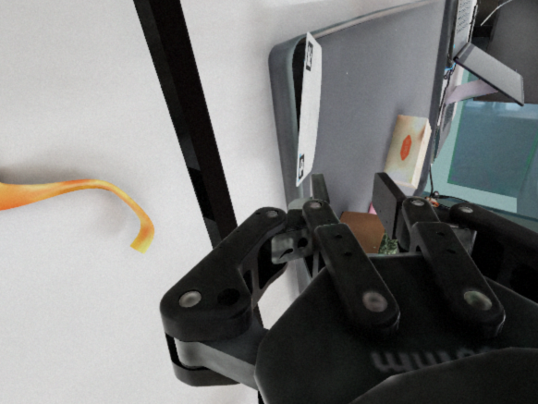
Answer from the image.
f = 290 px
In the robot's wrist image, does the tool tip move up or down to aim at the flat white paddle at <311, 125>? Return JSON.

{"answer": "up"}

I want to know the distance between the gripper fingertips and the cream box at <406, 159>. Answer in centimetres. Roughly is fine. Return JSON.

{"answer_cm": 45}

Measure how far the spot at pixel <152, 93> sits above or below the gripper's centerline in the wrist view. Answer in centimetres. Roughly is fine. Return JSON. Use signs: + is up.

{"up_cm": 5}

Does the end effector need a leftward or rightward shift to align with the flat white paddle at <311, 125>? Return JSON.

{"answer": "left"}

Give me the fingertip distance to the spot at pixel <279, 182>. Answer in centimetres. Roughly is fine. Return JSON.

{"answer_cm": 12}

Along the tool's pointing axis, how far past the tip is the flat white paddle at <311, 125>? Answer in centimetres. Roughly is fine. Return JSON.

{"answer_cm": 11}

